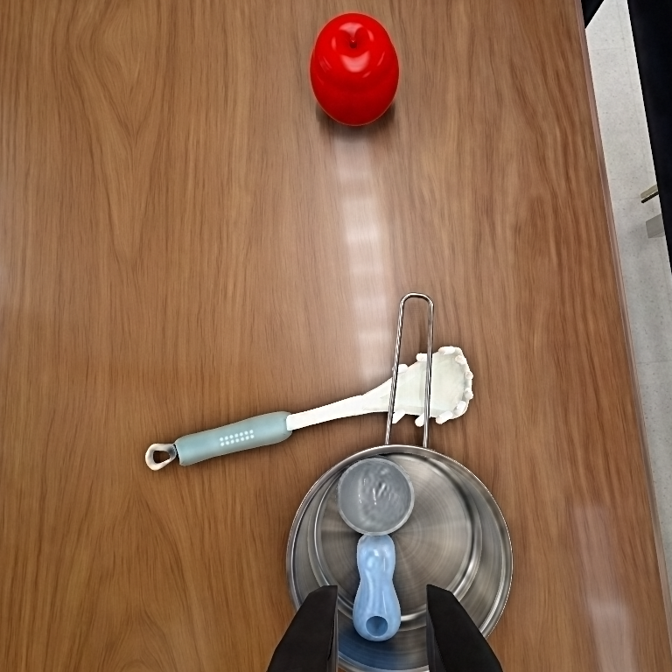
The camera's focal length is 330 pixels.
**Question:** I'm trying to aim at the scoop seen at column 383, row 499 — tell me the sideways and up/down shift. Give it in inches.
**Answer:** Right 0.1 inches; up 1.1 inches

**Question:** how much sideways and how much vertical for the gripper to target pixel column 413, row 412
Give it in inches.
**Answer:** Right 0.7 inches; up 2.8 inches

**Question:** hmm, pixel column 31, row 403... left of my hand or right?
**Answer:** Left

**Question:** Find the depth of the spaghetti server seen at column 245, row 440. Give it in inches.
**Answer:** Around 6.5 inches

**Question:** Going 0.7 inches along the direction the fingers point: short of the scoop seen at column 383, row 499 still? Yes or no?
**Answer:** Yes

**Question:** quick check: the spaghetti server seen at column 245, row 440 left or right of the tool tip
**Answer:** Left

**Question:** Would the gripper still be short of pixel column 522, row 190 after advancing 3 inches in the direction it points? Yes or no?
**Answer:** No

